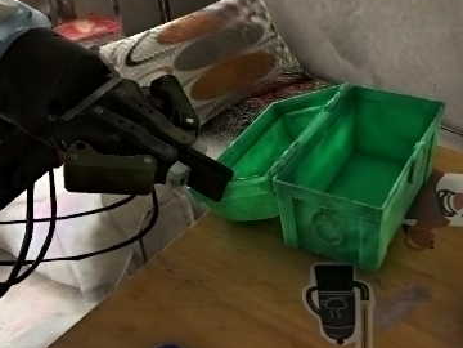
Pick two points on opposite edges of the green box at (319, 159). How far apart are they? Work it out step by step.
Actual size ≈ 15.1 cm
Edge pixels: (240, 134), (418, 190)
Size in pixels = √((418 − 240)² + (190 − 134)²) = 187 px
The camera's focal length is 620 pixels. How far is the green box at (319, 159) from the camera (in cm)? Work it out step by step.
Distance from the camera = focal length × actual size ÷ size in pixels = 620 × 15.1 ÷ 187 = 50.1 cm
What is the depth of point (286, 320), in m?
0.40
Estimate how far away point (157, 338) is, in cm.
39.0
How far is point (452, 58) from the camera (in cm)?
139.1
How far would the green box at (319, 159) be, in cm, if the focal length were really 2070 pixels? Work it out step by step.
Distance from the camera = focal length × actual size ÷ size in pixels = 2070 × 15.1 ÷ 187 = 167.1 cm
